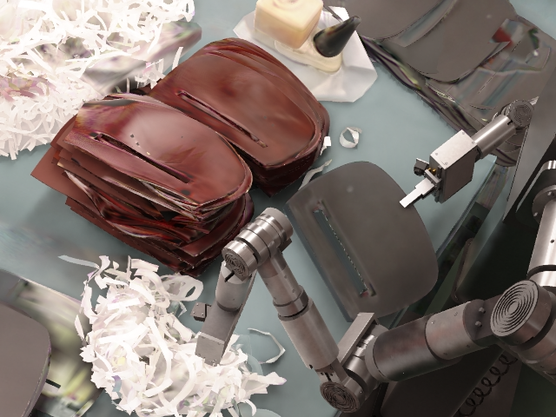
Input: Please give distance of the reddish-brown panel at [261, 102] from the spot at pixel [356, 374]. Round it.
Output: Estimated: 0.7 m.
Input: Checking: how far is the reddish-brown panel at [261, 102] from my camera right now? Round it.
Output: That's 2.2 m.
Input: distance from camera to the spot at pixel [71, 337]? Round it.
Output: I'd say 2.0 m.
